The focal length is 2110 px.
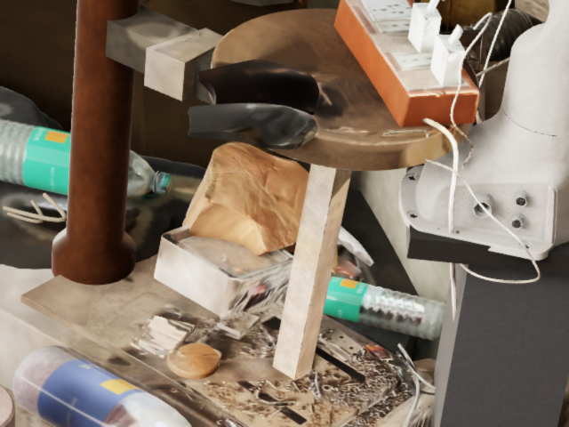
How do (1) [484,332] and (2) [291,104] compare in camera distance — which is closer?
(2) [291,104]

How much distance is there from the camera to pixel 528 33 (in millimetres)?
2323

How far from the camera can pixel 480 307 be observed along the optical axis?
2.44m

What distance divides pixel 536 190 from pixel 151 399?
1.743 ft

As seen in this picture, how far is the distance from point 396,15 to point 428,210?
226 millimetres

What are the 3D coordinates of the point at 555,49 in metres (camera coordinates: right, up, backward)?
(0.290, 0.176, -2.260)

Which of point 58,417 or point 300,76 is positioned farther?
point 58,417

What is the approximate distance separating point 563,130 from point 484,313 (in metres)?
0.25

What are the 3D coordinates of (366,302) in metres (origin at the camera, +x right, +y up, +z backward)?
(0.105, -0.114, -2.696)

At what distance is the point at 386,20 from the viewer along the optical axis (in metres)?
2.41

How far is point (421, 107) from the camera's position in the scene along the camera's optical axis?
7.512ft

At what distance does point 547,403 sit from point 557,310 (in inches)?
5.36

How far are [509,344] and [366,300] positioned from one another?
0.921 feet

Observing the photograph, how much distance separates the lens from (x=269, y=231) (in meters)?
2.72

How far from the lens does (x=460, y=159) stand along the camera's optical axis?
2.38 m

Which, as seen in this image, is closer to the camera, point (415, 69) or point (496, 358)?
point (415, 69)

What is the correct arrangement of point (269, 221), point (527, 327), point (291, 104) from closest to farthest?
point (291, 104)
point (527, 327)
point (269, 221)

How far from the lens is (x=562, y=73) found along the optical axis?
2.28m

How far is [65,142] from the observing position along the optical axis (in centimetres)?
282.5

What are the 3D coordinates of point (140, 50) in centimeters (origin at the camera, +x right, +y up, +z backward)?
(-17.2, 19.5, -252.3)

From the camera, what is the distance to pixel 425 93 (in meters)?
2.29

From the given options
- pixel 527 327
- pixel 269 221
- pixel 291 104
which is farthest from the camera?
pixel 269 221

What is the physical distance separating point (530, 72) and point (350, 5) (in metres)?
0.25
